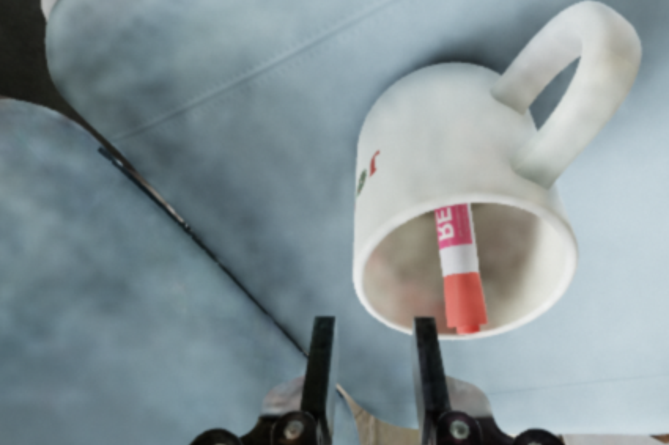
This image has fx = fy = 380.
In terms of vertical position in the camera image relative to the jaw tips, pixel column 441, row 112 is further up.
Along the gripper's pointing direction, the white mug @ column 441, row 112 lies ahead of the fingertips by 6.8 centimetres.
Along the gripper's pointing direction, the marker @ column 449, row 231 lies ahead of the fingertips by 5.2 centimetres.
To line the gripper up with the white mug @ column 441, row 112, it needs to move 2.7 centimetres to the right.
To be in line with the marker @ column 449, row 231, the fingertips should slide 3.5 centimetres to the right.
